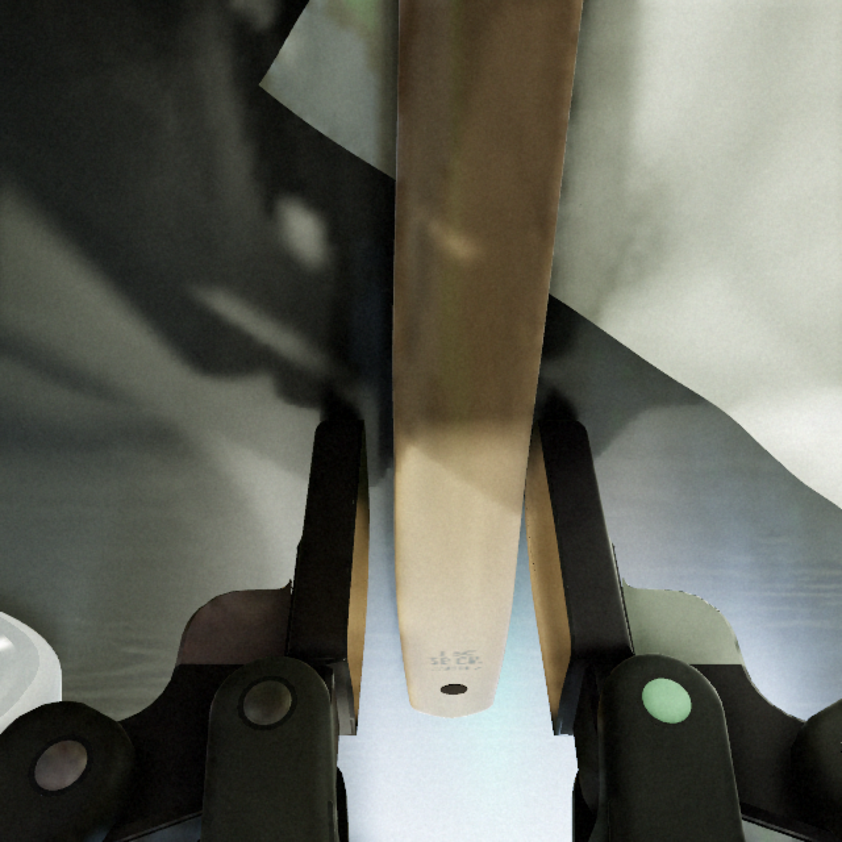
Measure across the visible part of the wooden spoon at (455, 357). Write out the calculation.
True size ~ 1.8 cm
Opposite edges: (392, 356), (540, 359)
Size in pixels = sqrt((540 - 392)**2 + (359 - 356)**2) = 148 px
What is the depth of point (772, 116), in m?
0.076
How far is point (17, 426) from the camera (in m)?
0.115
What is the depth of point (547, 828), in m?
0.311
